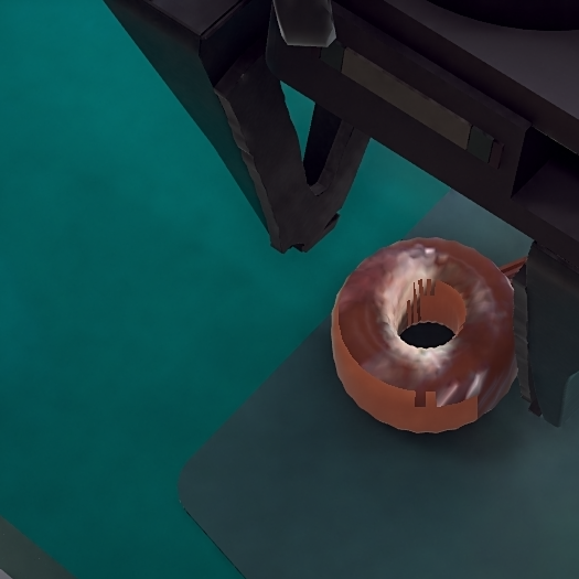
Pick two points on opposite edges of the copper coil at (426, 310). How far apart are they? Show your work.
Actual size ≈ 3.4 cm
Edge pixels: (416, 433), (433, 237)
Size in pixels = √((433 - 416)² + (433 - 237)²) = 197 px
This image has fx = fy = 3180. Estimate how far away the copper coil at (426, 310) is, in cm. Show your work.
Distance from the camera = focal length · actual size / size in pixels = 3180 · 3.4 / 197 = 54.9 cm
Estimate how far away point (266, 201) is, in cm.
51.6
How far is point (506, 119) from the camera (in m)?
0.44
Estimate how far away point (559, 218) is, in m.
0.45
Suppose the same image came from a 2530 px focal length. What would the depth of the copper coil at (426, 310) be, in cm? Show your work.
Distance from the camera = focal length · actual size / size in pixels = 2530 · 3.4 / 197 = 43.7 cm
